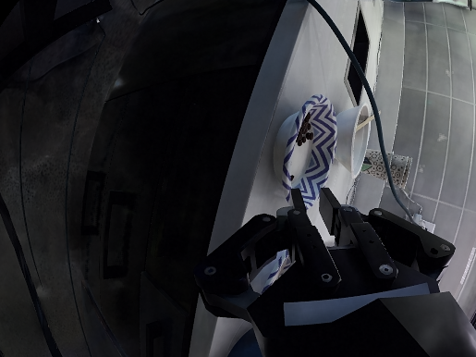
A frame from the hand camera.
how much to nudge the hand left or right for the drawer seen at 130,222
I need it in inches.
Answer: 12.2 to the left
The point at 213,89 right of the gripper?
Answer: no
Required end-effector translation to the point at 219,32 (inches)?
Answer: 4.4 to the left, 8.1 up, 9.3 forward
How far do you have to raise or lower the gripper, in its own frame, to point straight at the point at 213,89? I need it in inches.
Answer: 3.8 up
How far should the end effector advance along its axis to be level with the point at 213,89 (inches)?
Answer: 6.7
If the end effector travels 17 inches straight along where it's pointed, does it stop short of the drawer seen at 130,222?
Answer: no
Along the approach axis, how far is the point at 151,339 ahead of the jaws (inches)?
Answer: 0.2
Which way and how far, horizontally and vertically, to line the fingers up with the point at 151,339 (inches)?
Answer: 9.3 to the left, 10.7 down
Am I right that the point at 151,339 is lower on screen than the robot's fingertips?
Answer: yes
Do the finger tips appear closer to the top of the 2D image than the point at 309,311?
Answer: yes
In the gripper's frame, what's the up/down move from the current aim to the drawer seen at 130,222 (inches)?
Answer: 5.2 down
